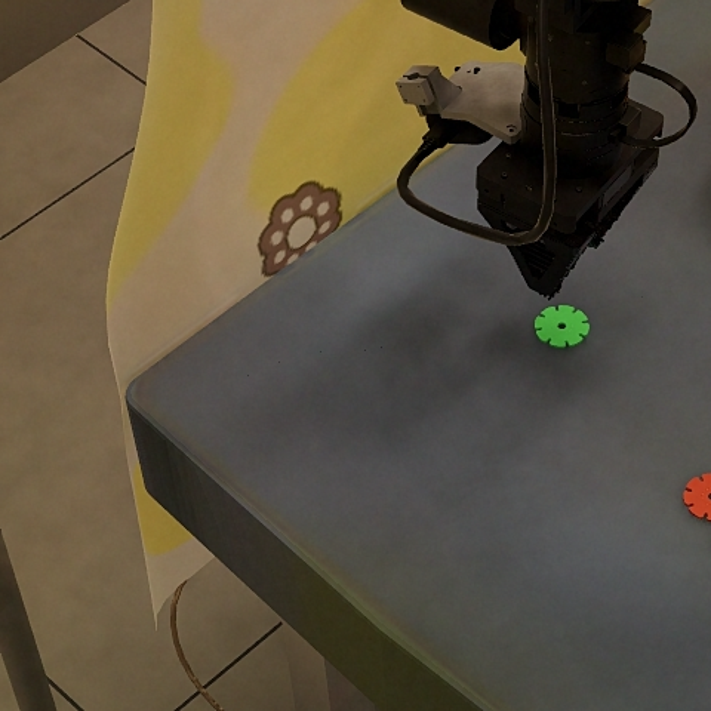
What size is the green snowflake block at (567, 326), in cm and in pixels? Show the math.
Actual size ≈ 3.3 cm
Opposite edges: (535, 326), (589, 326)
Apparent size = 589 - 535 = 54 px
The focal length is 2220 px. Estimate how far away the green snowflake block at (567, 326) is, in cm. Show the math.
Distance = focal length · actual size / apparent size = 2220 · 3.3 / 54 = 135.7 cm
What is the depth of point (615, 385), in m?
1.33
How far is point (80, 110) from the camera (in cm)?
258.8
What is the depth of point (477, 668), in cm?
120.3
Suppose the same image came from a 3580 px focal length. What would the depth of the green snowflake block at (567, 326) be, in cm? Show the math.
Distance = focal length · actual size / apparent size = 3580 · 3.3 / 54 = 218.8 cm
